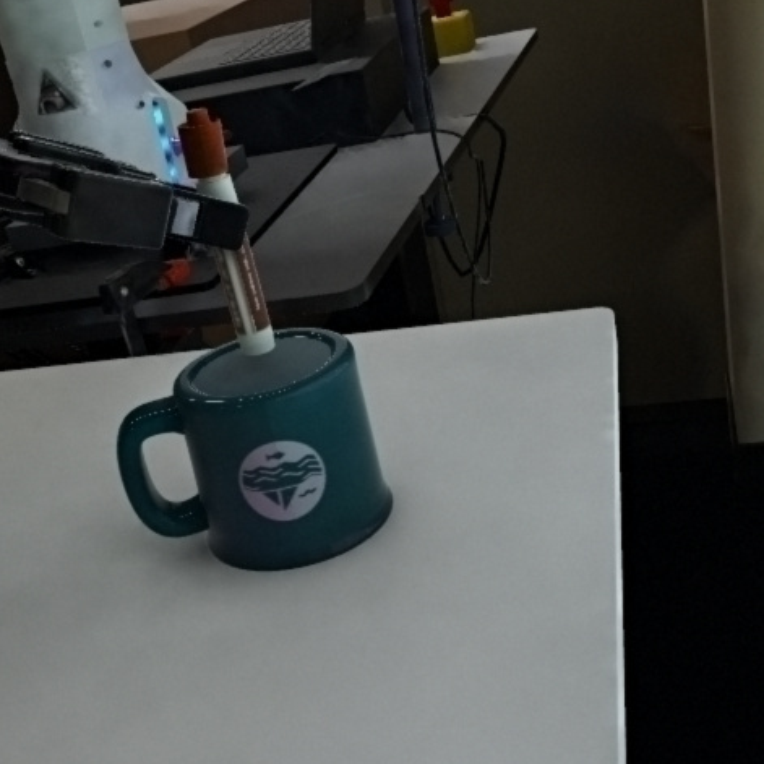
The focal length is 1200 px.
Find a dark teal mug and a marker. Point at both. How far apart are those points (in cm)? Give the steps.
Dark teal mug: at (330, 492), depth ~ 59.3 cm
Marker: at (240, 273), depth ~ 57.7 cm
Gap across the image ~ 11.4 cm
Depth gap = 59.3 - 57.7 = 1.6 cm
Straight-line distance = sqrt(gap across the image**2 + depth gap**2) = sqrt(11.4**2 + 1.6**2) = 11.5 cm
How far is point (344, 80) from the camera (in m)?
1.35
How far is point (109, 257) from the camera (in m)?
1.12
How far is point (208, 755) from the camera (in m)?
0.48
